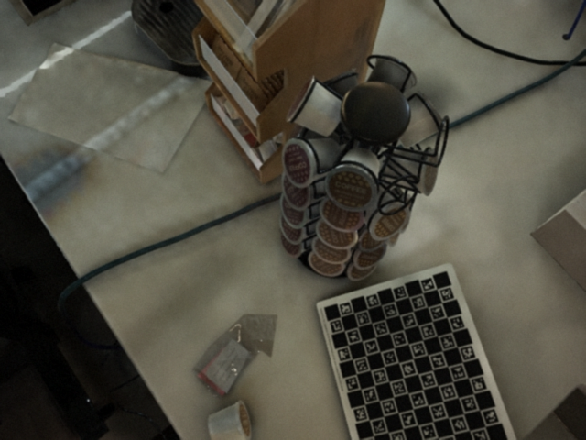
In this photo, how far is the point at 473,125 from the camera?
0.862m

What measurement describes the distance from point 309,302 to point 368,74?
0.420 m

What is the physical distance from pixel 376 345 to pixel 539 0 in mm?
744

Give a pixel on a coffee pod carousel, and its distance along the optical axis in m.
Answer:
[381,118], 0.461 m

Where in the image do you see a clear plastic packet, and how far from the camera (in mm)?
[244,331], 701 mm

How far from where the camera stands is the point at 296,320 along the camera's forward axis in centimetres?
73.1

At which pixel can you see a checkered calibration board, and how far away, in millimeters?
(384, 348), 692 millimeters

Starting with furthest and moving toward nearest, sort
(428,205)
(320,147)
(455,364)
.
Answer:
(428,205)
(455,364)
(320,147)

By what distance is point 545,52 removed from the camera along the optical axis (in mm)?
924

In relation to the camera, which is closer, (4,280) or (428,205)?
(428,205)

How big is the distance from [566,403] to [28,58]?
1064 millimetres

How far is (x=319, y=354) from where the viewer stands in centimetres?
71.5

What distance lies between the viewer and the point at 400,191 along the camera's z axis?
669 mm

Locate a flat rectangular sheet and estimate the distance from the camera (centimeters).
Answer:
(56,103), 84.8 centimeters

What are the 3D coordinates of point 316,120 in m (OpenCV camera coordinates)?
(0.022, -0.095, 0.484)

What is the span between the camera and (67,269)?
163.2cm

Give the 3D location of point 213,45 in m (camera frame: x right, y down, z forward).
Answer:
(-0.110, -0.243, 0.705)

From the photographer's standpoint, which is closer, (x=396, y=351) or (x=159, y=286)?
(x=396, y=351)

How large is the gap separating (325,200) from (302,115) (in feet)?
0.287

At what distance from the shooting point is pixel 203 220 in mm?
782

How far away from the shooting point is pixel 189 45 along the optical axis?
855 mm
